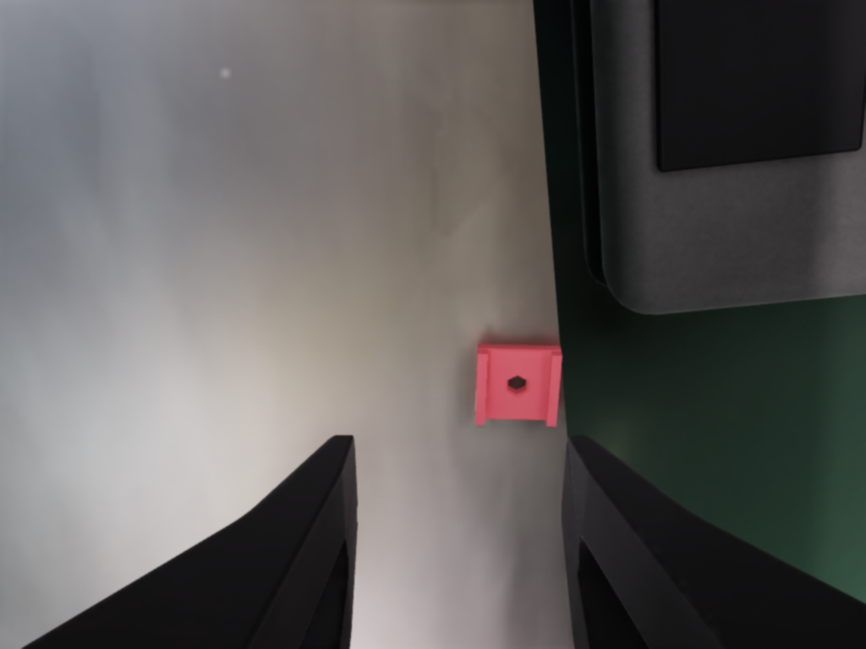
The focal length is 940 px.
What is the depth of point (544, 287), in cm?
15.0
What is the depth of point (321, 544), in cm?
9.6
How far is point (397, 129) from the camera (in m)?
0.14
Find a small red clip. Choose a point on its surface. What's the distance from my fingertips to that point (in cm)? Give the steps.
Where the fingertips would meet: pixel (460, 473), depth ≈ 12.9 cm
Small red clip: pixel (492, 366), depth ≈ 15.5 cm
Forward = object depth - fingertip depth = 15.5 - 12.9 = 2.6 cm
Right of the fingertips ≈ 0.6 cm
Down from the fingertips ≈ -1.4 cm
Distance = √(forward² + right² + down²) = √(2.6² + 0.6² + (-1.4)²) = 3.0 cm
